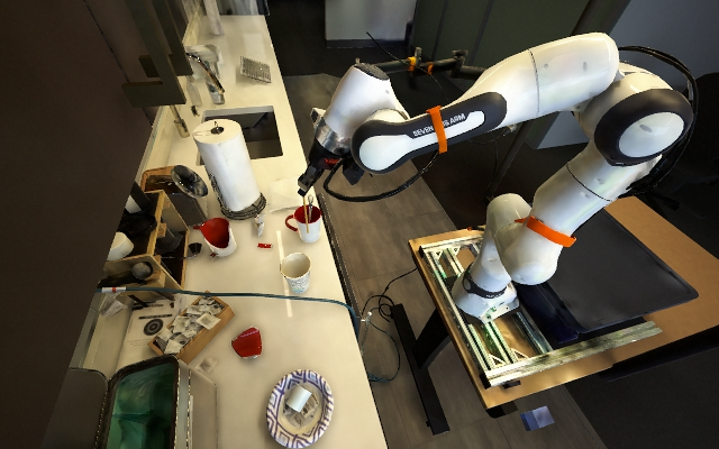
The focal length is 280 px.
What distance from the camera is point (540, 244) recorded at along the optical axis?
0.594 meters

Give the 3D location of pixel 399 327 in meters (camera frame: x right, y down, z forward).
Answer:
(0.230, 0.592, 1.588)

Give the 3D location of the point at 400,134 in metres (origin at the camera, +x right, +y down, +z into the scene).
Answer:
(0.068, -0.151, 0.461)

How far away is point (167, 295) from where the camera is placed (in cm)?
78.6

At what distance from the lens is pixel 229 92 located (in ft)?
5.677

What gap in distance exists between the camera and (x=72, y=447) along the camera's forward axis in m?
0.411

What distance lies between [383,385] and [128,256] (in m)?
1.313

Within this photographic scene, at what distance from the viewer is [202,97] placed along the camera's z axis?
1.669 m

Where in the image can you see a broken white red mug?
(215, 238)

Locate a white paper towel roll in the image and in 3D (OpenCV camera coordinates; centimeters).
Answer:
(225, 155), at (-41.4, -21.3, 85.1)

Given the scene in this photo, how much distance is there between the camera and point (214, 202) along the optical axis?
3.600ft

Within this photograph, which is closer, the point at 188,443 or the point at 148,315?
the point at 188,443

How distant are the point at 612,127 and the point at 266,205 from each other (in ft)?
3.352

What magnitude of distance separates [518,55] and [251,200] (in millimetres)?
901

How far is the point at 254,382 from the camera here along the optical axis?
2.283 ft

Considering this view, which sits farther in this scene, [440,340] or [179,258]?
[440,340]

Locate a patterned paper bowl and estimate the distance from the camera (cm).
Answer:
[310, 378], 68.6 cm

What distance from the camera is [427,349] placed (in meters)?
1.289

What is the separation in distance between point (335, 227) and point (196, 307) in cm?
148.0

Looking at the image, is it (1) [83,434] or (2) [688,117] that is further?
(1) [83,434]
